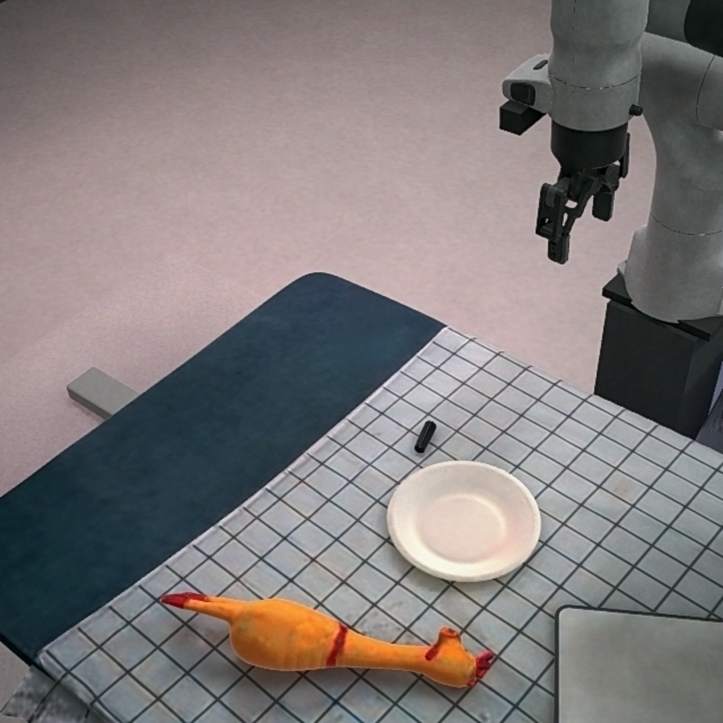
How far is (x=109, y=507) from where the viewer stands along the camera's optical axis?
1.236 meters

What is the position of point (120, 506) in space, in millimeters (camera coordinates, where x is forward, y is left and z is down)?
(1237, 294, 177)

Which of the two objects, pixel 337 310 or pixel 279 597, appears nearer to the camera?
pixel 279 597

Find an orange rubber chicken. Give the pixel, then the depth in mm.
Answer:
(280, 629), 1020 mm

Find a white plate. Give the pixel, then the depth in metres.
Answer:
[479, 528], 1.183 metres

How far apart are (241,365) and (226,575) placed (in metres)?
0.356

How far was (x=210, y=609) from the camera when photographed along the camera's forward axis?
1.053 metres

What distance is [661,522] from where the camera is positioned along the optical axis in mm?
1180

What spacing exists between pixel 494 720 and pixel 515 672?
0.058 m

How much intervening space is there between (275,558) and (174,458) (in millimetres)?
214

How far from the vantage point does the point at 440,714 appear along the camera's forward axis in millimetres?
1016

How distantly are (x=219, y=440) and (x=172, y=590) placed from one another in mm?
233

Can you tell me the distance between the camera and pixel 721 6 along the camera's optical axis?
0.893m

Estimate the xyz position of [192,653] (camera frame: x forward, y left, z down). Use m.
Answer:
(1.080, 0.180, 0.311)

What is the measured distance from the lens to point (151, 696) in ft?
3.429

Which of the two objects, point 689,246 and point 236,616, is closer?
point 236,616

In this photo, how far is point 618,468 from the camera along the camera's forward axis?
124.4cm

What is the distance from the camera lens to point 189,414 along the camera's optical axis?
1350 millimetres

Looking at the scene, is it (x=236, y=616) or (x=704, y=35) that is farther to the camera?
(x=236, y=616)
